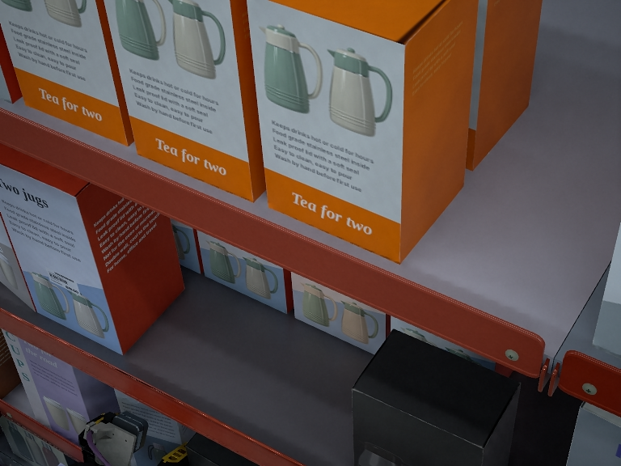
camera range to the spot at pixel [244, 324] (inches) = 50.8
the spot at pixel [228, 14] depth estimate (inches) = 30.6
the spot at pixel [110, 288] depth estimate (inches) = 46.7
depth gap the spot at pixel [535, 381] vs the spot at pixel [616, 408] (inches) = 17.3
